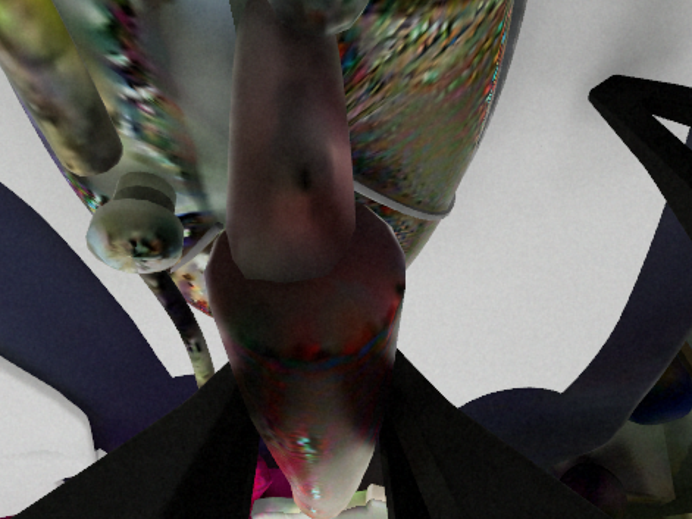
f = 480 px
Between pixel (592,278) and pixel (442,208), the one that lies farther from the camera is pixel (592,278).
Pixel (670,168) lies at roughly 5in from the camera.
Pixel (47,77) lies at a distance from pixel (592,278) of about 11in.
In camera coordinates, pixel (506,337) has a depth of 12in.
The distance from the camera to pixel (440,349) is 13in.
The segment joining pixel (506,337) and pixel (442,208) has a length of 8in.
